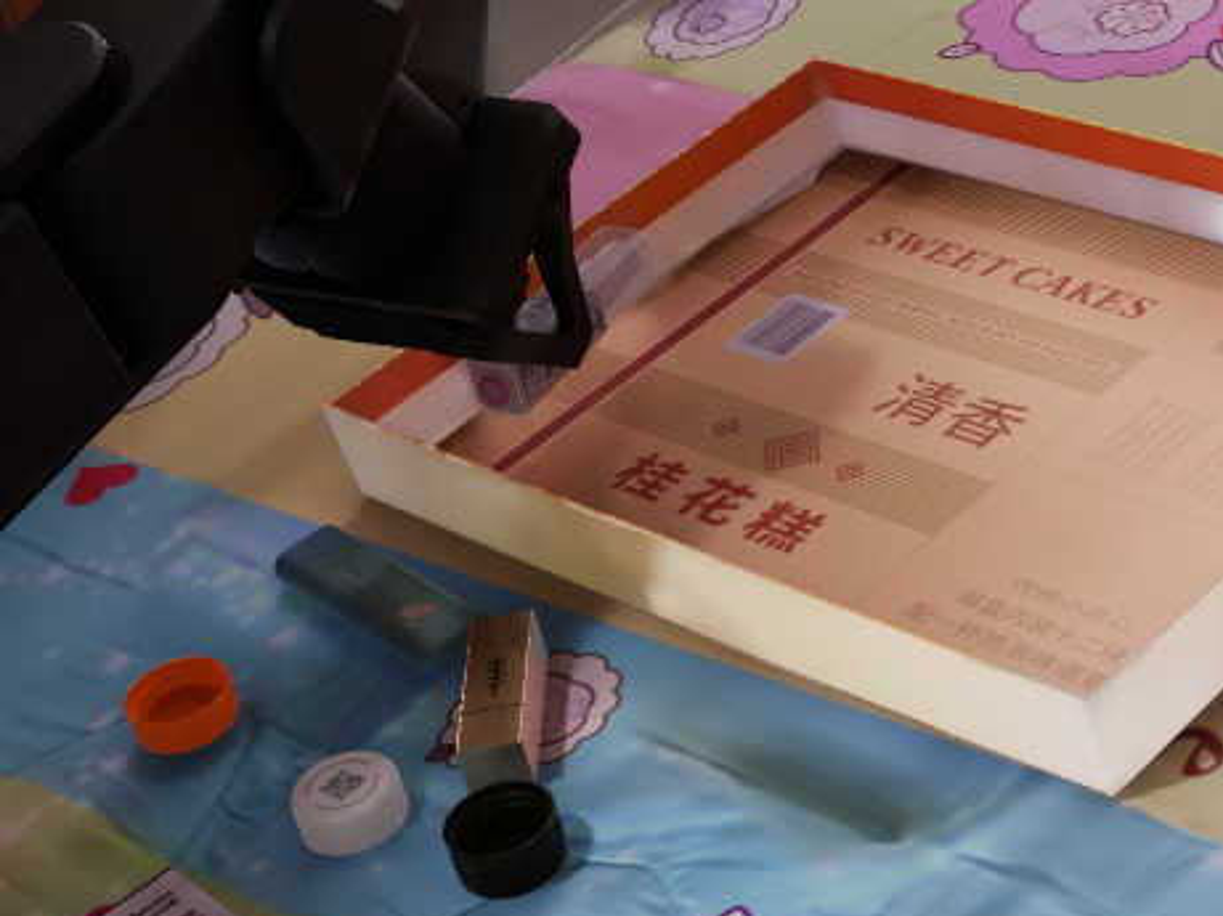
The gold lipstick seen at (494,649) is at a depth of 893 millimetres.
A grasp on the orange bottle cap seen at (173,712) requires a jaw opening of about 30 millimetres.
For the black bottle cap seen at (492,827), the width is 30 millimetres.
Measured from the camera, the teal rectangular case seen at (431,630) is 917 millimetres away.
